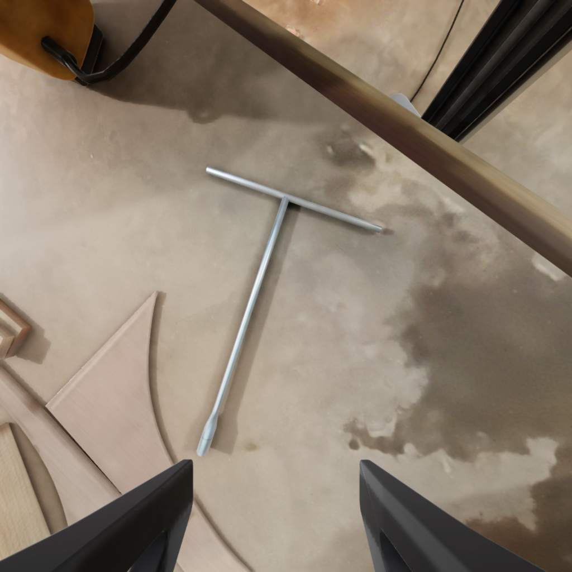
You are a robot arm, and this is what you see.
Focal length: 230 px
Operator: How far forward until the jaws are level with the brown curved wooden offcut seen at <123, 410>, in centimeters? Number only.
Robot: 21.0
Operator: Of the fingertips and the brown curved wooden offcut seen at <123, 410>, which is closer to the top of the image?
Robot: the brown curved wooden offcut seen at <123, 410>
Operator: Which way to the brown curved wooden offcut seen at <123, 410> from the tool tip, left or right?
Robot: left
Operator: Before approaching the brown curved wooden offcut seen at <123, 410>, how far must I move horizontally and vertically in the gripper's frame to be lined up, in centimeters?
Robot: 19.2 left; 9.4 down
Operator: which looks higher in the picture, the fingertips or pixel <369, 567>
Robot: the fingertips
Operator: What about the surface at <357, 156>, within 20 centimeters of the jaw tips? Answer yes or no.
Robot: no
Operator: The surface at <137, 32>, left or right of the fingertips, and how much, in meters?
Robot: 0.161 left
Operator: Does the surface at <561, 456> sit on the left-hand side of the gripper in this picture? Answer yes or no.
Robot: no
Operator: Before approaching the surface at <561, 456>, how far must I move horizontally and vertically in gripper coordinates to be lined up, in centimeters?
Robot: 27.1 right; 11.0 down
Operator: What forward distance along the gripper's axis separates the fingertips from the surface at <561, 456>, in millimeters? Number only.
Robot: 157
